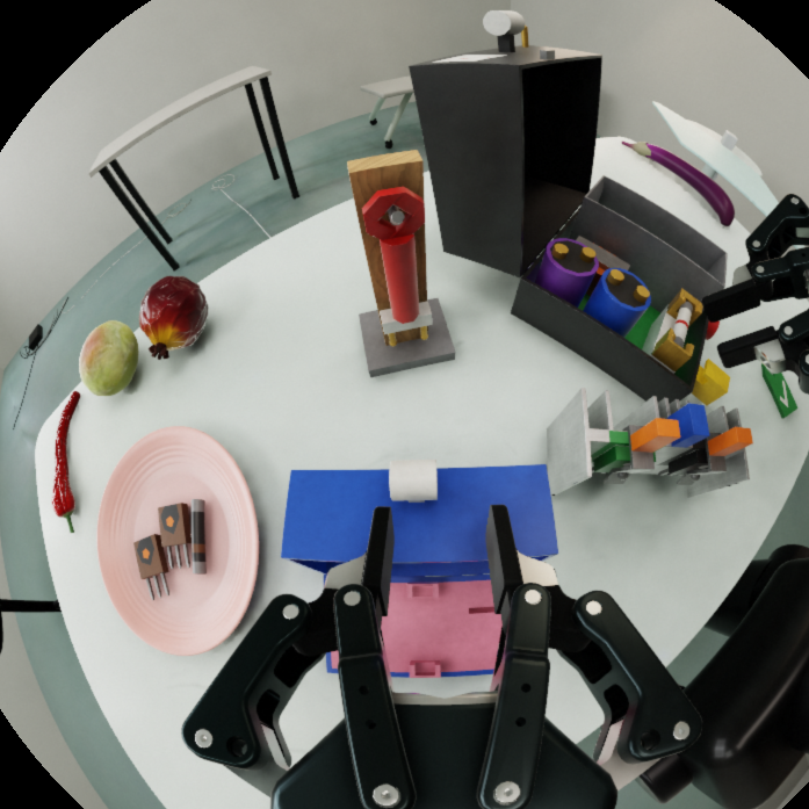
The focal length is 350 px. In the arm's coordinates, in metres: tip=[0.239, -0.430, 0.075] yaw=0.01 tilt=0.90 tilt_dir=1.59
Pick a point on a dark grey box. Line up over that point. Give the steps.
Dark grey box: pixel (541, 147)
Where the gripper would land: (439, 523)
Error right in the picture ≈ 0.115 m
Error up in the picture ≈ 0.372 m
Picture right, in the arm's axes = (cos(yaw), sin(yaw)) = (cos(0.01), sin(0.01)) = (1.000, 0.010)
Picture up, in the arm's axes = (-sin(yaw), cos(yaw)) = (-0.010, 1.000)
Move = error right × picture right + error up × picture up = 0.115 × (1.000, 0.010) + 0.372 × (-0.010, 1.000) = (0.111, 0.373) m
New position = tip + move = (0.239, -0.430) + (0.111, 0.373) = (0.350, -0.057) m
Distance to move = √(0.111² + 0.373²) = 0.389 m
Lined up before the move (within 0.02 m)? 0.389 ≥ 0.02, so no
